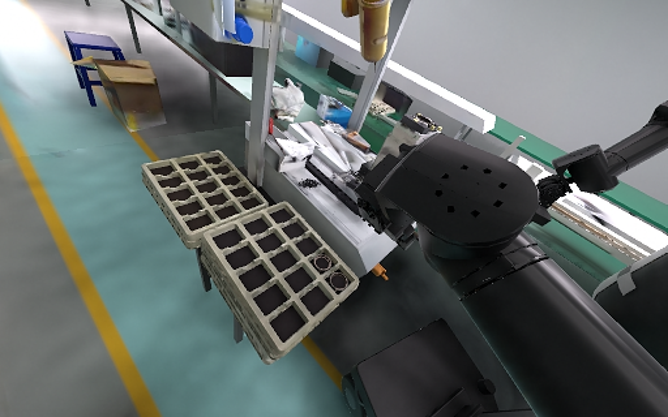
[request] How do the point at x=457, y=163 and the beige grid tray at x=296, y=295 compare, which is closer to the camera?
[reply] the point at x=457, y=163
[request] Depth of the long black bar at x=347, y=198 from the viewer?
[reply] roughly 63.9 centimeters
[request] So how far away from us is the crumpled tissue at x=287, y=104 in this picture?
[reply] roughly 107.4 centimeters
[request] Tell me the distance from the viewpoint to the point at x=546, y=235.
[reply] roughly 119.3 centimeters
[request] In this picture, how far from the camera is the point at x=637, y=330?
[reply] roughly 38.4 centimeters
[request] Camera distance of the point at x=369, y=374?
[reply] roughly 89.6 centimeters
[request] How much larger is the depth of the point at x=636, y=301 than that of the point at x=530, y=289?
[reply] roughly 24.0 centimeters
